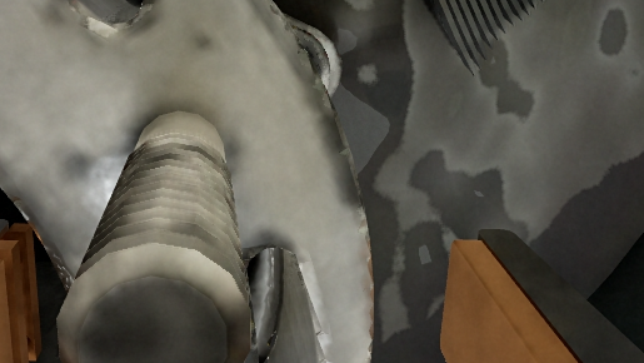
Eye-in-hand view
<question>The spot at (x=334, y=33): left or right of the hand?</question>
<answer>right</answer>
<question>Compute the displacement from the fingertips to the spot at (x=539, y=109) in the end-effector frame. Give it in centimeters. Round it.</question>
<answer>7 right, 0 up, 8 forward</answer>
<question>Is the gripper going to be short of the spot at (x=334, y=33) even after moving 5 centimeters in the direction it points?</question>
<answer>Yes.</answer>
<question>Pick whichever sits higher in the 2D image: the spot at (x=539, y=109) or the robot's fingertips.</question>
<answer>The spot at (x=539, y=109).</answer>
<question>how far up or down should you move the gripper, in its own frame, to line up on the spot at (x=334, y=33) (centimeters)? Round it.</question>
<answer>2 up</answer>
